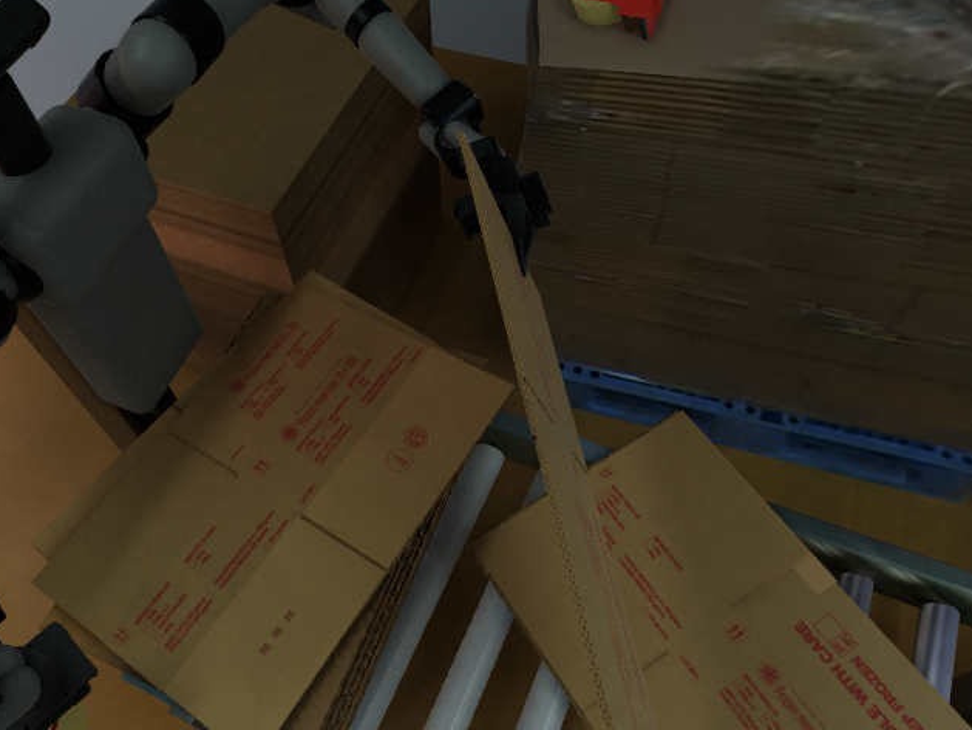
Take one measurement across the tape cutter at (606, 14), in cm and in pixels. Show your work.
Actual size ≈ 12.5 cm
Endpoints: (577, 14), (659, 14)
Size in the image = 659 - 577 = 82 px
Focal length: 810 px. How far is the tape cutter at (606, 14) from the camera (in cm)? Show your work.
Depth = focal length · actual size / size in the image = 810 · 12.5 / 82 = 123.5 cm
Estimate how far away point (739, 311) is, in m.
1.613
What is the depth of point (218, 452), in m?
1.045
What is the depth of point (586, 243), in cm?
157.7
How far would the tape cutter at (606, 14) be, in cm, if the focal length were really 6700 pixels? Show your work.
Depth = focal length · actual size / size in the image = 6700 · 12.5 / 82 = 1021.3 cm
